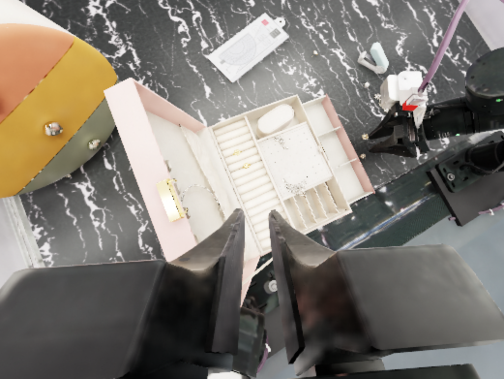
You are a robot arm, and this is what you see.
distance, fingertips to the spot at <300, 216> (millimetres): 234
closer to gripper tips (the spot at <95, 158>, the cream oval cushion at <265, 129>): cream oval cushion at <265, 129>
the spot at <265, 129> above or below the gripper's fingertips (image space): above
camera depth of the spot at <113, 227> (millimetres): 385
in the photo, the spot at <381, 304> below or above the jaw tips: below
